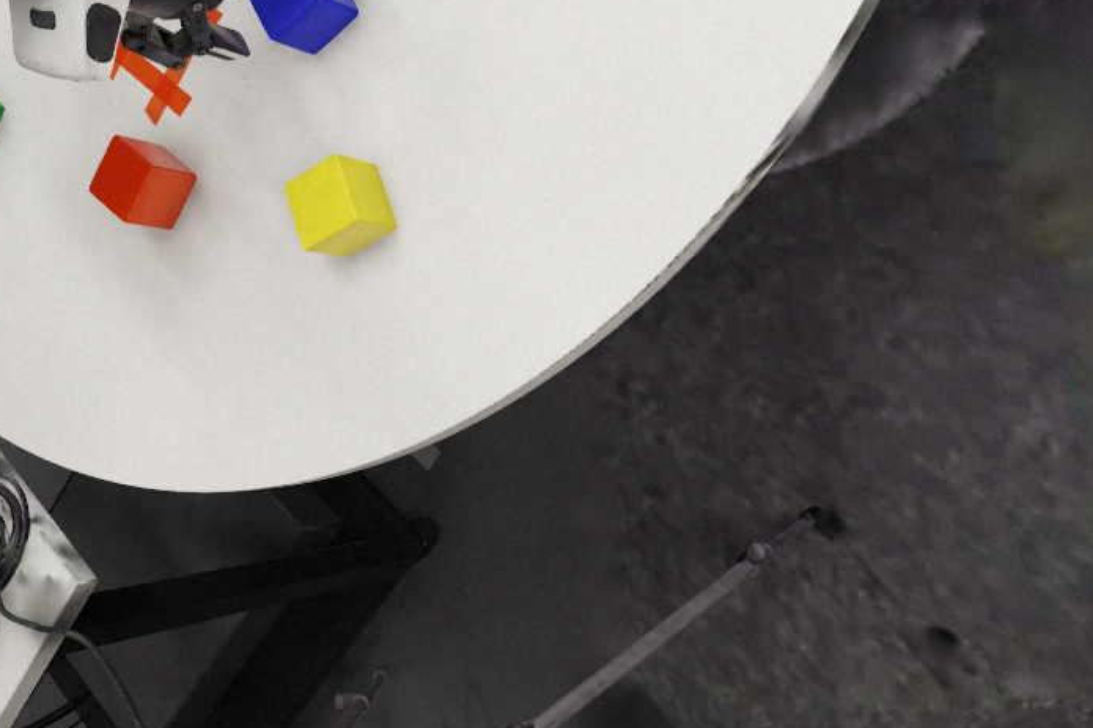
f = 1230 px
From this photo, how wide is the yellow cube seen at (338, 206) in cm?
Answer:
6.6 centimetres or so.
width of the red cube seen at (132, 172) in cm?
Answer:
Close to 6.9 centimetres.
